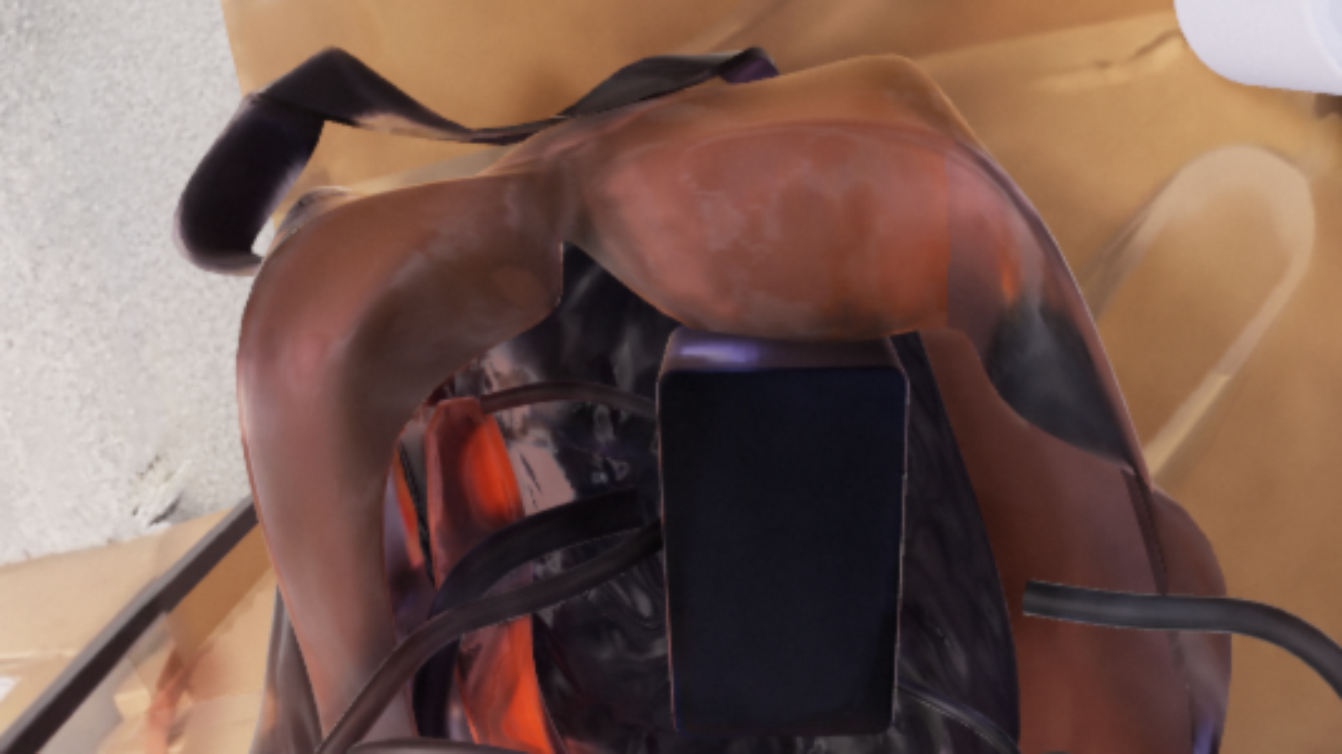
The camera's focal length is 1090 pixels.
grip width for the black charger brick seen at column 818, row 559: 0.03 meters
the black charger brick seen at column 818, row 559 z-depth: 0.15 meters
